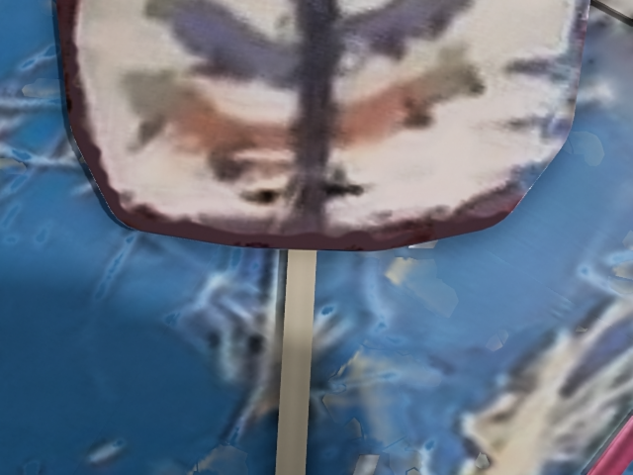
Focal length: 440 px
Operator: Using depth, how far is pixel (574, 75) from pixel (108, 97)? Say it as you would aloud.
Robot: fourteen centimetres
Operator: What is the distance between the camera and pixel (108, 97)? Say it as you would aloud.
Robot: thirteen centimetres
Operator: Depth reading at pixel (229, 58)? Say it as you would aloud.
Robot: thirteen centimetres
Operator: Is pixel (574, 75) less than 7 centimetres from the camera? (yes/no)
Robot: no
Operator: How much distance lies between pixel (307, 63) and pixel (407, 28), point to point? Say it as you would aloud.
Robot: three centimetres
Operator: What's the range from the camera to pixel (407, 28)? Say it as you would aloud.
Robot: thirteen centimetres
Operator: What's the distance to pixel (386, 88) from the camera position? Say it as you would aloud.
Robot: thirteen centimetres
